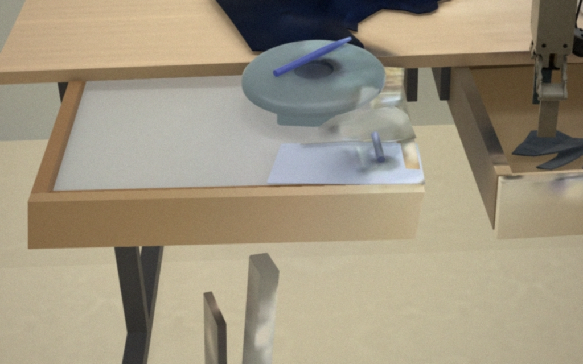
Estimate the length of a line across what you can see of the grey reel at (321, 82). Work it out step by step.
Actual size ≈ 16.9 cm
Edge pixels: (241, 79), (384, 86)
Size in pixels = √((384 − 241)² + (86 − 79)²) = 143 px
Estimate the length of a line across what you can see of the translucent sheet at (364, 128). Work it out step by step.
Actual size ≈ 12.3 cm
Edge pixels: (307, 137), (410, 121)
Size in pixels = √((410 − 307)² + (137 − 121)²) = 104 px
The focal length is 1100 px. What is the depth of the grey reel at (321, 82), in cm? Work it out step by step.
Depth = focal length × actual size ÷ size in pixels = 1100 × 16.9 ÷ 143 = 130.0 cm
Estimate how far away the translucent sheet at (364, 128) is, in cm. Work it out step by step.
Depth = focal length × actual size ÷ size in pixels = 1100 × 12.3 ÷ 104 = 130.1 cm
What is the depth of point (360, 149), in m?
1.22
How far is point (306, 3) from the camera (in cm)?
144.8
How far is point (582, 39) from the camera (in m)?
1.23
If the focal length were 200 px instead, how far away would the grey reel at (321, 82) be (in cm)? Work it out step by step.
Depth = focal length × actual size ÷ size in pixels = 200 × 16.9 ÷ 143 = 23.6 cm
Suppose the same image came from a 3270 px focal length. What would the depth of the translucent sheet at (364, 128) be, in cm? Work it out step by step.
Depth = focal length × actual size ÷ size in pixels = 3270 × 12.3 ÷ 104 = 386.7 cm
